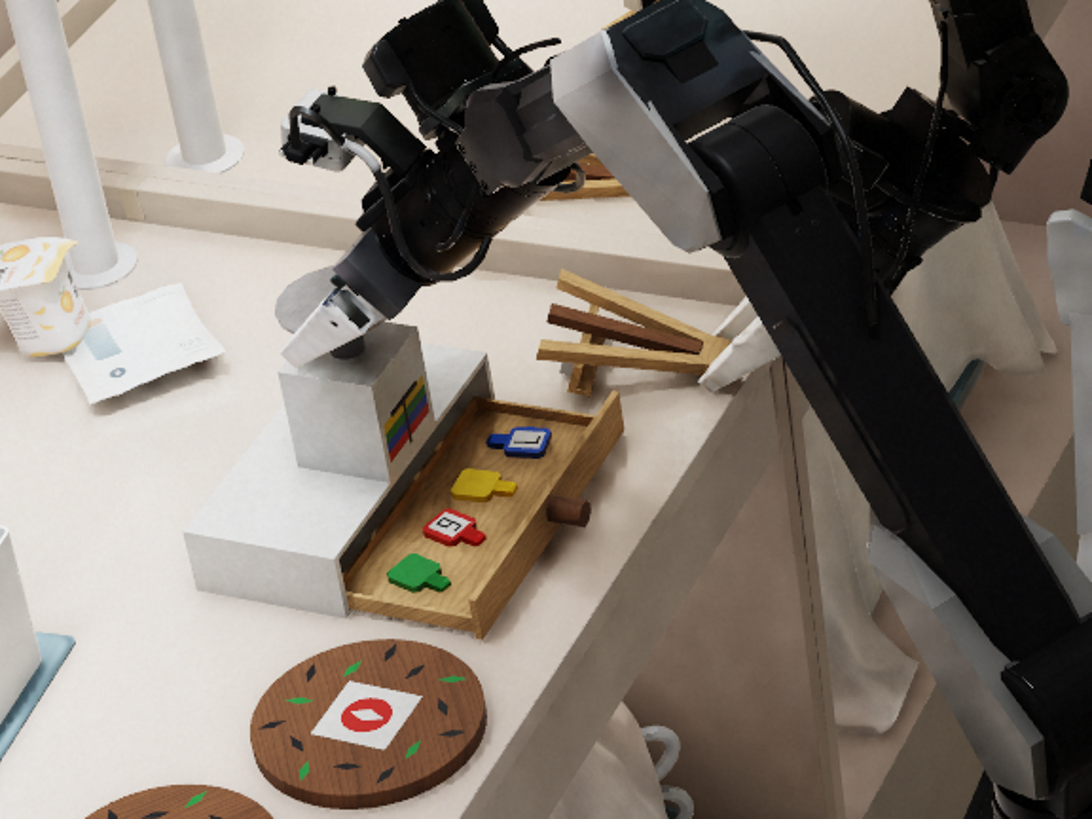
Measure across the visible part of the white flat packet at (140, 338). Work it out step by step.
Actual size ~ 9.2 cm
Edges: (70, 366), (198, 316)
Size in pixels = sqrt((198 - 70)**2 + (366 - 316)**2) = 137 px
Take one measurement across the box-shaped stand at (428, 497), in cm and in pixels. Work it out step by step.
Actual size ~ 20.0 cm
Edges: (254, 441), (551, 537)
Size in pixels = sqrt((551 - 254)**2 + (537 - 441)**2) = 312 px
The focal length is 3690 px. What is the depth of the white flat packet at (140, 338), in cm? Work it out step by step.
Depth = focal length * actual size / size in pixels = 3690 * 9.2 / 137 = 247.8 cm
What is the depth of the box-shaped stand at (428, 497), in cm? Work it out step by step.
Depth = focal length * actual size / size in pixels = 3690 * 20.0 / 312 = 236.5 cm
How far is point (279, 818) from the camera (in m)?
2.06
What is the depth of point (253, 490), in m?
2.24
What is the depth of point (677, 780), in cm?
269.2
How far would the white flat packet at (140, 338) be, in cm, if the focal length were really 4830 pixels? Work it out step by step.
Depth = focal length * actual size / size in pixels = 4830 * 9.2 / 137 = 324.4 cm
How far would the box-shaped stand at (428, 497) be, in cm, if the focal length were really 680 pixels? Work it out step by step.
Depth = focal length * actual size / size in pixels = 680 * 20.0 / 312 = 43.6 cm
